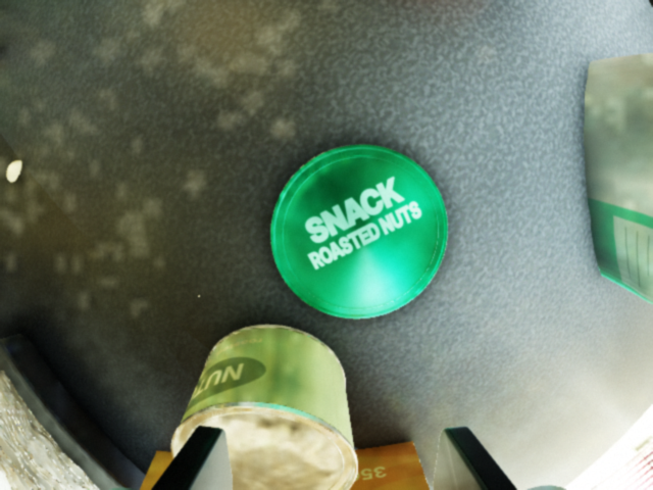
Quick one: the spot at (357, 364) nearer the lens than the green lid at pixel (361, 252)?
no
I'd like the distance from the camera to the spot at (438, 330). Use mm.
~183 millimetres
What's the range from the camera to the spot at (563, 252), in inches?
~6.9 inches
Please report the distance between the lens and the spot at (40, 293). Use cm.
~16.7 centimetres
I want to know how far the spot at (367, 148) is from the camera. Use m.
~0.148 metres
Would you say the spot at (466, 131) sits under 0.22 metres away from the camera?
yes
